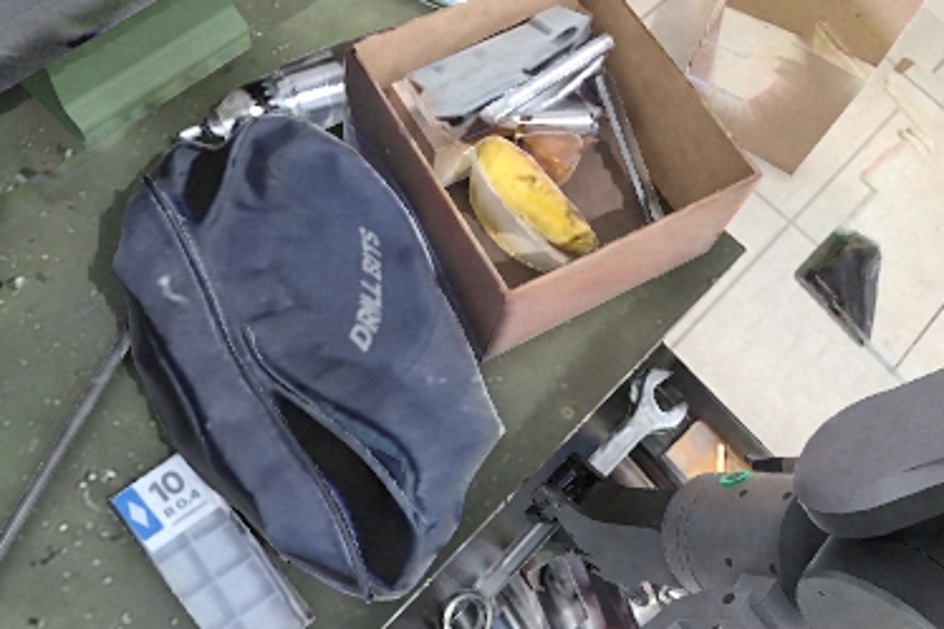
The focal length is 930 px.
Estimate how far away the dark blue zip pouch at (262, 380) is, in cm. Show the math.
Real span ≈ 14.1 cm
Edges: (161, 426), (446, 298)
Span in the image = √((446 − 161)² + (426 − 298)²) = 312 px
Depth = focal length × real span ÷ span in the image = 930 × 14.1 ÷ 312 = 42.0 cm
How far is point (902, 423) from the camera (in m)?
0.29
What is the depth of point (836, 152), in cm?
161.4
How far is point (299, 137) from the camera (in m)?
0.45
